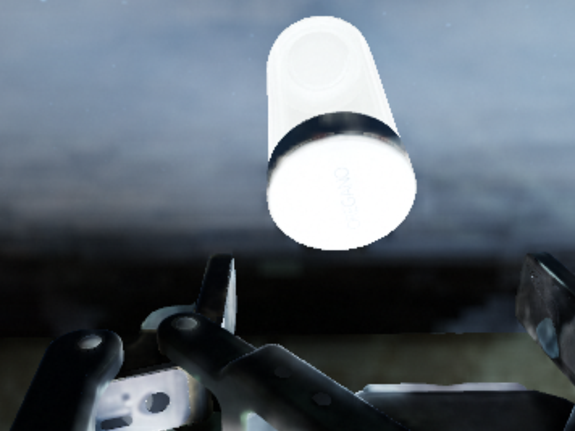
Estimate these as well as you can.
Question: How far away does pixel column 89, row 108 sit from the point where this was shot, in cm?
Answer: Maybe 23.5 cm.

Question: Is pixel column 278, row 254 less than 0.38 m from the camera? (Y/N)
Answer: Y

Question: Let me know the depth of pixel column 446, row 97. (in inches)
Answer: Approximately 9.4 in.

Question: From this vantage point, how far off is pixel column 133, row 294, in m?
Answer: About 0.319 m.

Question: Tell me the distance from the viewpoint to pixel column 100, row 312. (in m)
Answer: It's about 0.329 m away.

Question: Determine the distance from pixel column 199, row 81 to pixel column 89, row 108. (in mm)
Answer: They're about 51 mm apart.

